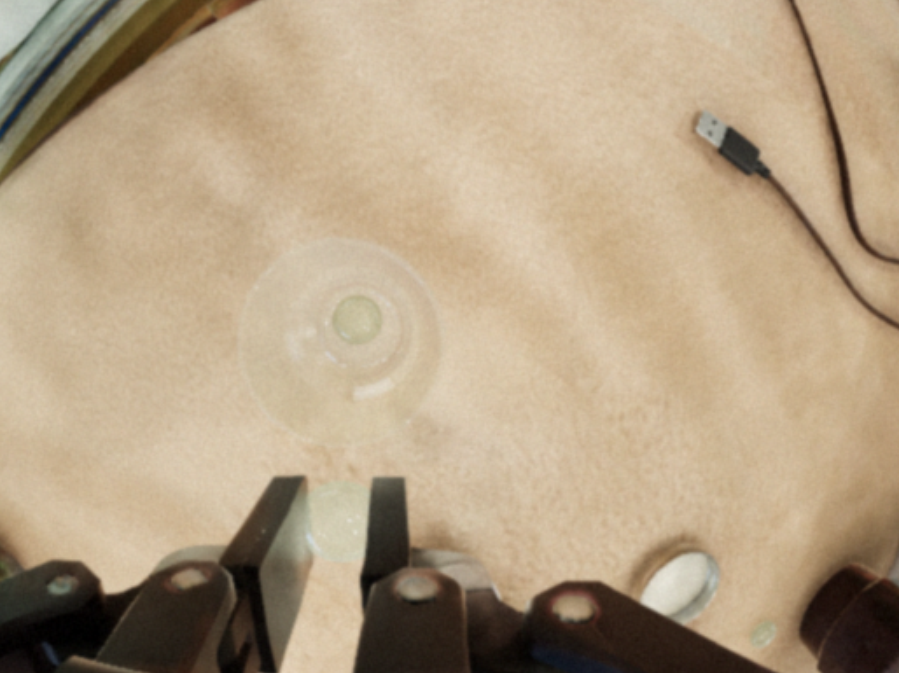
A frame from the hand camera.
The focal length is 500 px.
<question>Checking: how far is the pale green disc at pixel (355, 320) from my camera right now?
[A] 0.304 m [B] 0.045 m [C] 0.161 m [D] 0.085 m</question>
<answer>C</answer>
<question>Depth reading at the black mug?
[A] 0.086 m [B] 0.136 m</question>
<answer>B</answer>
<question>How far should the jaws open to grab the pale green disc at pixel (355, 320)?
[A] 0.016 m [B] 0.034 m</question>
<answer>A</answer>
